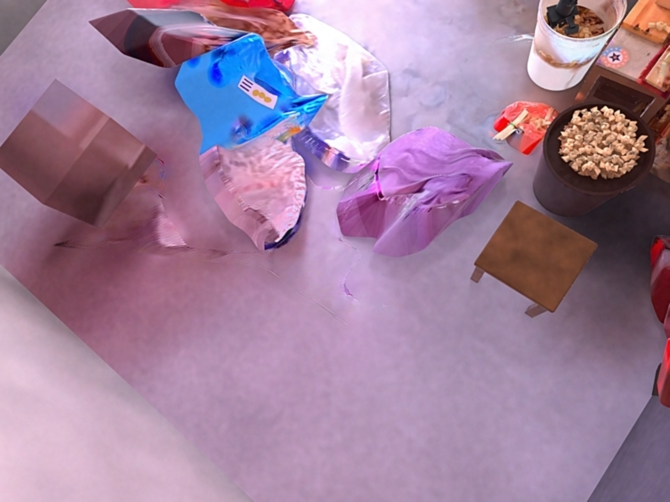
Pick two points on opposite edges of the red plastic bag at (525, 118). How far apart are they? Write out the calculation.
Actual size ~ 21.3 cm
Opposite edges: (508, 144), (536, 102)
Size in the image = sqrt((536 - 508)**2 + (144 - 102)**2) = 50 px
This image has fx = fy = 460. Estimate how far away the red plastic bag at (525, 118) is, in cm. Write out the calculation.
Distance = focal length * actual size / size in the image = 460 * 21.3 / 50 = 196.0 cm
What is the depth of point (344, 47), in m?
2.200
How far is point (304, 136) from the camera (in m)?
2.151
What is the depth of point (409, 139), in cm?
194.0
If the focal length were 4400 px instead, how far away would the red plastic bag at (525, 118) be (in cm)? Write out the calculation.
Distance = focal length * actual size / size in the image = 4400 * 21.3 / 50 = 1874.4 cm
